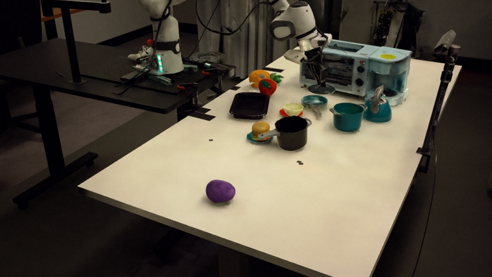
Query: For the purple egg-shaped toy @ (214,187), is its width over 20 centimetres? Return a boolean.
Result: false
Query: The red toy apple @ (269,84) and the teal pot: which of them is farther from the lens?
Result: The red toy apple lies farther out.
